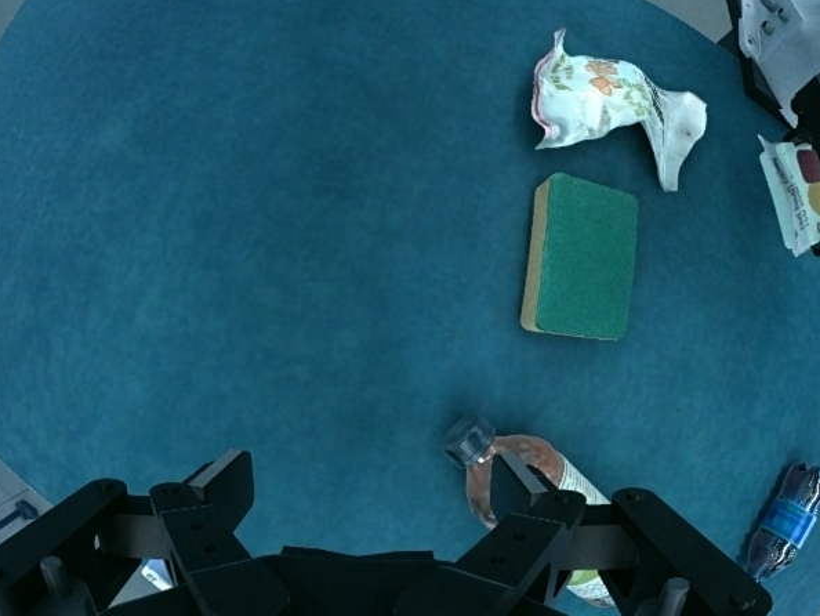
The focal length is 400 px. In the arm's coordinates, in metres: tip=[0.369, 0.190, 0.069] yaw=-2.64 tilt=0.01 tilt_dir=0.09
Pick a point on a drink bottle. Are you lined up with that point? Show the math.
Drink bottle: pixel (790, 493)
Spot straight below the gripper: (380, 403)
Error right in the picture ≈ 0.408 m
Error up in the picture ≈ -0.132 m
Picture right, in the arm's axes = (cos(yaw), sin(yaw)) = (cos(-2.64), sin(-2.64)) = (-0.877, -0.481)
Picture up, in the arm's axes = (-sin(yaw), cos(yaw)) = (0.481, -0.877)
Move = error right × picture right + error up × picture up = 0.408 × (-0.877, -0.481) + (-0.132) × (0.481, -0.877) = (-0.421, -0.080) m
Goal = tip + move = (0.369, 0.190) + (-0.421, -0.080) = (-0.052, 0.110) m
Distance to move = √((-0.421)² + (-0.080)²) = 0.429 m
Lined up (within 0.02 m)? 0.429 ≥ 0.02, so no
